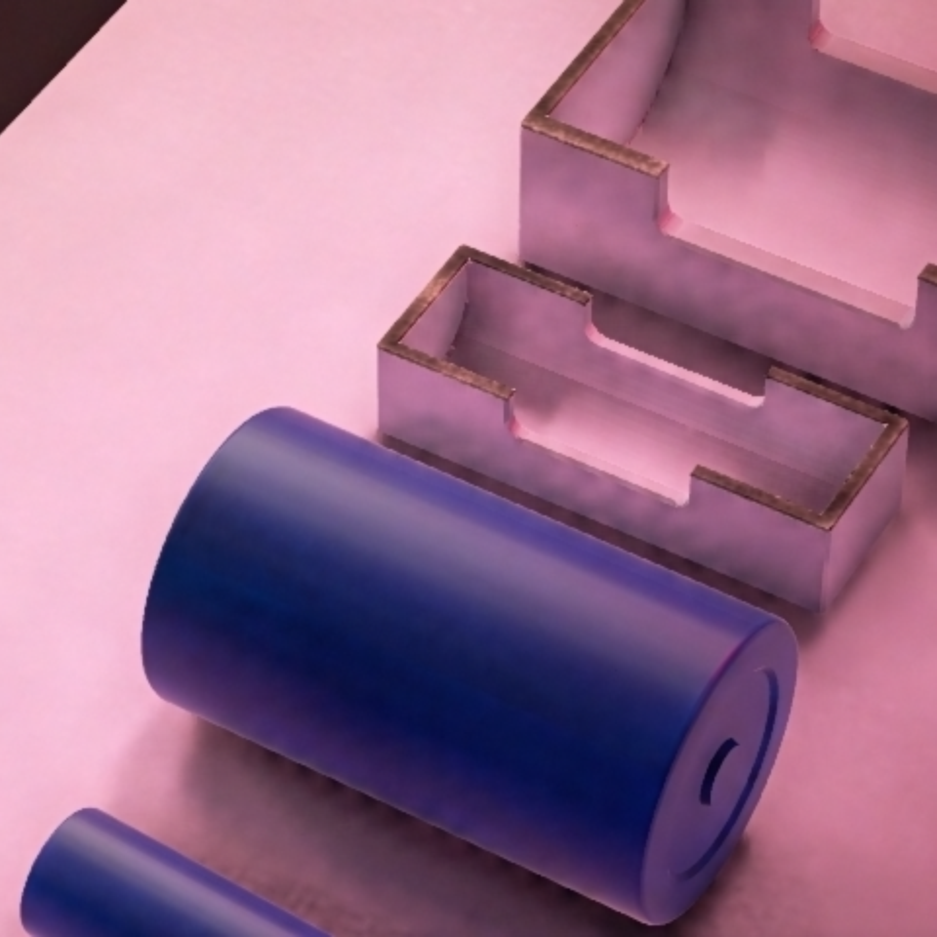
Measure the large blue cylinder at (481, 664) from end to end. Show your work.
Physical size ≈ 6.5 cm
Edge pixels: (172, 524), (761, 792)
Apparent size = √((761 - 172)² + (792 - 524)²) = 647 px
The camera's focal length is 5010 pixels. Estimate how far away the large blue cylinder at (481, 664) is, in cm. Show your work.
Distance from the camera = focal length × physical size / apparent size = 5010 × 6.5 / 647 = 50.3 cm
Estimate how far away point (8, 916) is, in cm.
50.5
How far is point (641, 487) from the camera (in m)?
0.533
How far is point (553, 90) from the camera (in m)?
0.557
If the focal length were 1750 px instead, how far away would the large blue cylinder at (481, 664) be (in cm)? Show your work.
Distance from the camera = focal length × physical size / apparent size = 1750 × 6.5 / 647 = 17.6 cm
